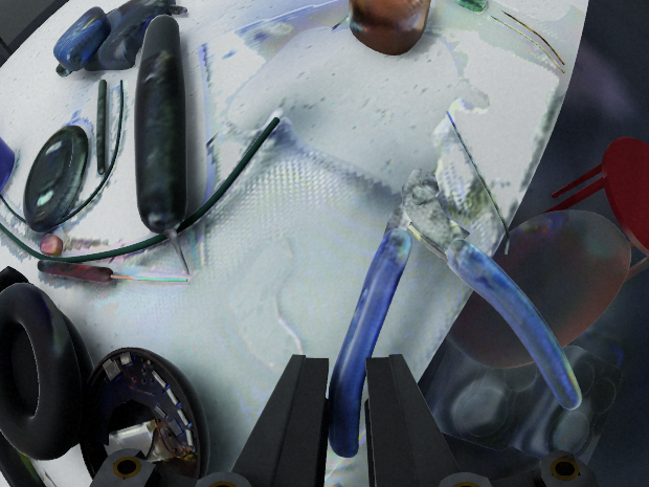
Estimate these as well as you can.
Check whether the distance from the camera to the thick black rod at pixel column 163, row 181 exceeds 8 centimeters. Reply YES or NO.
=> YES.
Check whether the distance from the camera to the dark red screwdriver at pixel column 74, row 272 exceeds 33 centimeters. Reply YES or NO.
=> NO.
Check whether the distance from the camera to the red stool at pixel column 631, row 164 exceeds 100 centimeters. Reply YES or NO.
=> NO.
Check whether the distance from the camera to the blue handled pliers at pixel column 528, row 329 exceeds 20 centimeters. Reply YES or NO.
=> NO.
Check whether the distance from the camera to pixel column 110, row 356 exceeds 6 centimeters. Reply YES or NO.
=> YES.
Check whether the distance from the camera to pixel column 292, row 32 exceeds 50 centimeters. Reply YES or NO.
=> NO.
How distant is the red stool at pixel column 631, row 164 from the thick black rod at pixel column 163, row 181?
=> 80.4 centimeters.
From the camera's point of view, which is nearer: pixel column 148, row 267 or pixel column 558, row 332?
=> Pixel column 148, row 267.
